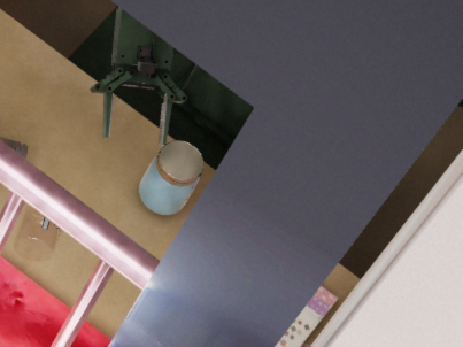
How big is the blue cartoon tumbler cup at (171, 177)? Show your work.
Actual span ≈ 12.9 cm
Endpoints: (152, 210), (191, 144)
Span in pixels = √((191 - 152)² + (210 - 144)²) = 77 px
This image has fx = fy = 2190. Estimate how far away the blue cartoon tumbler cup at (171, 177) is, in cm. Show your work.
Distance = focal length · actual span / span in pixels = 2190 · 12.9 / 77 = 366.9 cm
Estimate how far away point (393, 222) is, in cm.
442.4
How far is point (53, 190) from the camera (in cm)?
253.1
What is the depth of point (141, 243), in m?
3.627
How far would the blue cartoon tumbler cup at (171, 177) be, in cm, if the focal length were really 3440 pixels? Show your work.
Distance = focal length · actual span / span in pixels = 3440 · 12.9 / 77 = 576.3 cm
